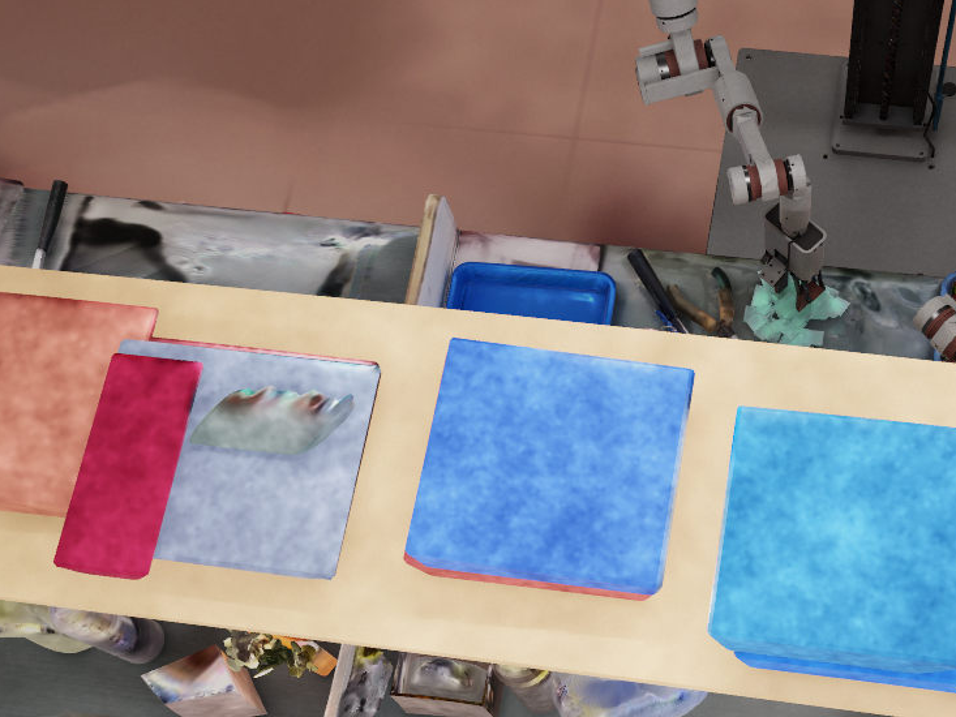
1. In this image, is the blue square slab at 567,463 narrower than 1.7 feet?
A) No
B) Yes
B)
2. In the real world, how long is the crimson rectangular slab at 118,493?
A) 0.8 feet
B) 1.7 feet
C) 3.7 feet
A)
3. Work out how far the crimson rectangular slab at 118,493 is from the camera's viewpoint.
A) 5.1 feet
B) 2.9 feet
A)
